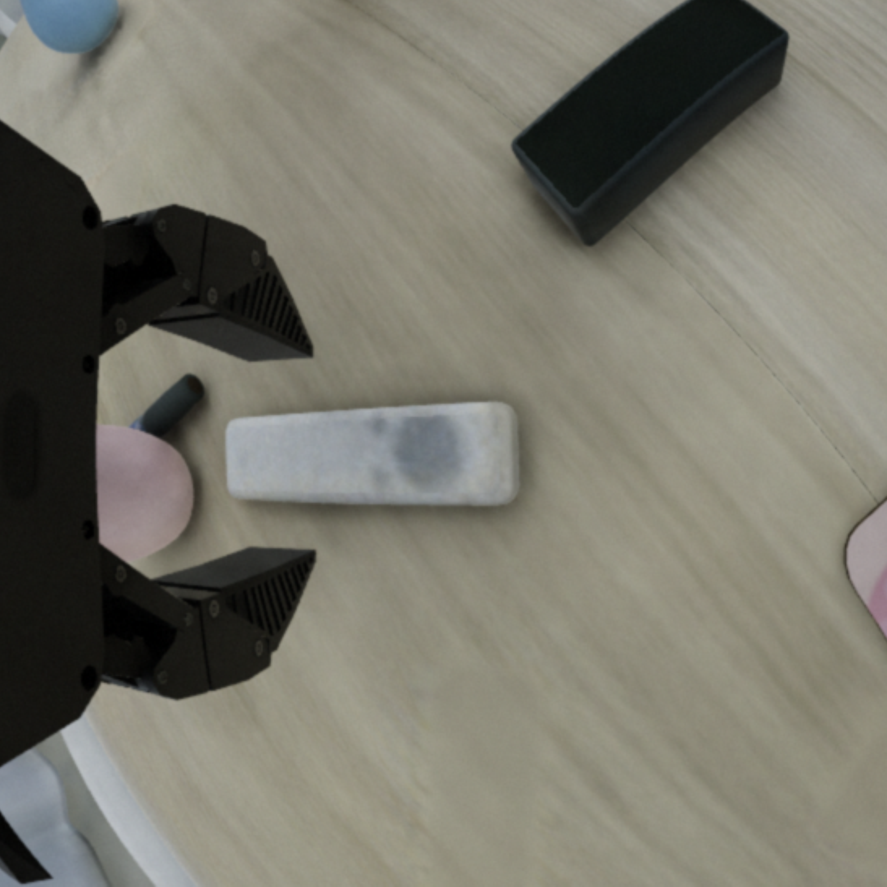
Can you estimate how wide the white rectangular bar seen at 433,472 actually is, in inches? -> Looks like 1.5 in.
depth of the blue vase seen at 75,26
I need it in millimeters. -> Depth: 320 mm.
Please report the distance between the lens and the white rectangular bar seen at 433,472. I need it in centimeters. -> Depth: 21.5 cm.
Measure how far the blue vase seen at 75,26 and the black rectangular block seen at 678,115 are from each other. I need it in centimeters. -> Around 53.8 cm, point to point.
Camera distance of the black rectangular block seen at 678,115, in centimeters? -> About 17.3 cm.
